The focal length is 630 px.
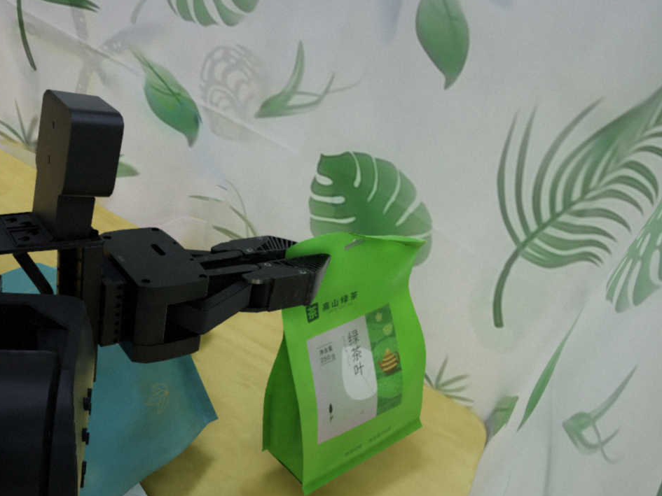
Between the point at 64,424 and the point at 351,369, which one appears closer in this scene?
the point at 64,424

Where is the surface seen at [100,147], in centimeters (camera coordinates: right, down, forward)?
(-11.8, -5.2, 32.3)

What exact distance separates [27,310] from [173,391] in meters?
0.254

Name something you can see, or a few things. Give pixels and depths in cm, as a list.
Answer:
- green tea bag pouch (367, 369): 55.6 cm

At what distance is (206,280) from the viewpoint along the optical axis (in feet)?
1.267

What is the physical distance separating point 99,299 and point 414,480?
0.413m

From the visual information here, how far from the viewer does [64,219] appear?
0.335 meters

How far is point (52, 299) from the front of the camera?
0.313m

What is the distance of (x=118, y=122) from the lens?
1.069 feet

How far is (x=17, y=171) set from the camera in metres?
0.834

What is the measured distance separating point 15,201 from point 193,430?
1.380ft

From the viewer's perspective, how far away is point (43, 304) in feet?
1.008

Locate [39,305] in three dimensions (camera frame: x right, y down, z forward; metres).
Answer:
(-0.142, 0.028, 0.306)

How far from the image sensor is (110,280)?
36.6 cm

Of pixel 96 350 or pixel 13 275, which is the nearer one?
pixel 96 350

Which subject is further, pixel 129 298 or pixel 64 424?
pixel 129 298

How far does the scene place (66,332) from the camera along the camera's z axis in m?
0.295

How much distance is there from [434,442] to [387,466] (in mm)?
71
